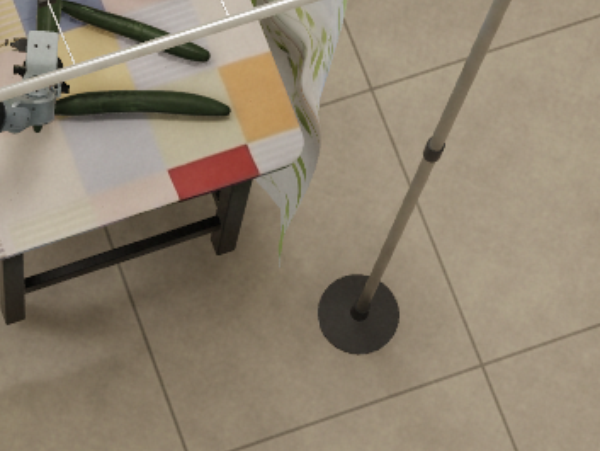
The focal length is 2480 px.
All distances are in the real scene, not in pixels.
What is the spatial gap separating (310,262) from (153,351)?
0.36m

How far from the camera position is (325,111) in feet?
16.27

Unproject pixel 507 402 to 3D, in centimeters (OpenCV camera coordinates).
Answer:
(40.0, 34.1, 481.8)

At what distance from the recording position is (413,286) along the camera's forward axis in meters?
4.87

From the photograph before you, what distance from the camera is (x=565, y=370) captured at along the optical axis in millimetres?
4849

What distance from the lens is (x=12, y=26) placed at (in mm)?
4154

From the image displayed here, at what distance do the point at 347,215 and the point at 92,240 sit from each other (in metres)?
0.51

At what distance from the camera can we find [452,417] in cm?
479.9

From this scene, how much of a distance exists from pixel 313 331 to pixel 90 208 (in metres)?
0.87

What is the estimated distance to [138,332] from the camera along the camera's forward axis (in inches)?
188.49

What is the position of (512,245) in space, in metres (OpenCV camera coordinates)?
(0.418, 0.040, 4.913)

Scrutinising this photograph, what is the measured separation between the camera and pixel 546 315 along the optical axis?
192.03 inches

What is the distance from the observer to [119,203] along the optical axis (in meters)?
4.08
